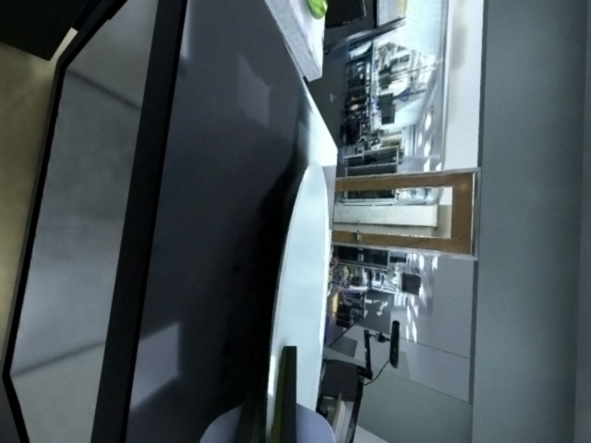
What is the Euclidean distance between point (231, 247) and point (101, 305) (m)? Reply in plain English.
They're about 0.232 m apart.
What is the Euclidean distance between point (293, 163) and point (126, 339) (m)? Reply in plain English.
They're about 0.156 m apart.
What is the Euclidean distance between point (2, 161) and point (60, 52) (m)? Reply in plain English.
They're about 0.140 m apart.
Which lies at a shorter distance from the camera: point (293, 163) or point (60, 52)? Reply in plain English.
Point (293, 163), by the look of it.
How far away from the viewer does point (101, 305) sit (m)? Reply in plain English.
0.203 m from the camera.
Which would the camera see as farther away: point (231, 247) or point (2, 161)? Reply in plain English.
Point (2, 161).
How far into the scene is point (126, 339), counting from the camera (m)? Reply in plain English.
I'd estimate 0.067 m.
